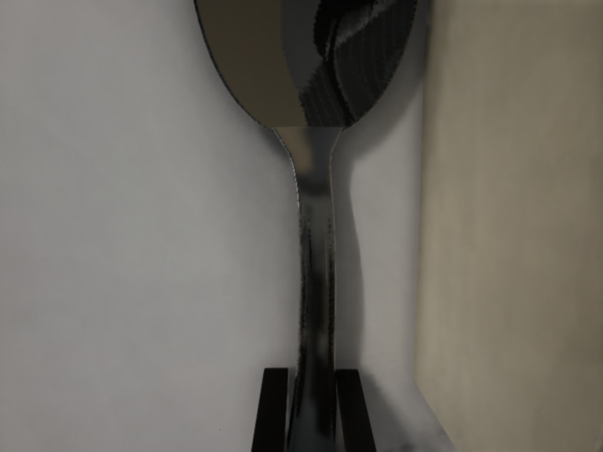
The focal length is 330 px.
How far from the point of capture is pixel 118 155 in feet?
0.251

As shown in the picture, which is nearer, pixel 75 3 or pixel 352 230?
pixel 75 3

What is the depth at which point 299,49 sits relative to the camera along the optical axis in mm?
76

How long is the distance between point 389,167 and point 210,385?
8.2cm

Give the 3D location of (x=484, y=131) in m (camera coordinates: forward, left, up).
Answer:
(0.067, -0.037, 0.019)

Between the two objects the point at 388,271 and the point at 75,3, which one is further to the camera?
the point at 388,271

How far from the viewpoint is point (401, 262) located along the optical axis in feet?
0.331

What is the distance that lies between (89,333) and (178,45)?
74 mm

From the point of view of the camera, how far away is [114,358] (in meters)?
0.087

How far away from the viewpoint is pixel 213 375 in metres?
0.096

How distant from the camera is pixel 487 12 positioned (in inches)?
2.47

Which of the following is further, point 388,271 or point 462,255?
point 388,271

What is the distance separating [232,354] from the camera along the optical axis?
0.095 meters

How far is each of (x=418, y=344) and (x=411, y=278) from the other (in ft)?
0.077

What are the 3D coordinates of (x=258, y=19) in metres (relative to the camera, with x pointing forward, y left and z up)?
(0.071, 0.009, 0.045)

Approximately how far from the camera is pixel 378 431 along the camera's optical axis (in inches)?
4.67

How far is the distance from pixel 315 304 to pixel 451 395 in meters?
0.050
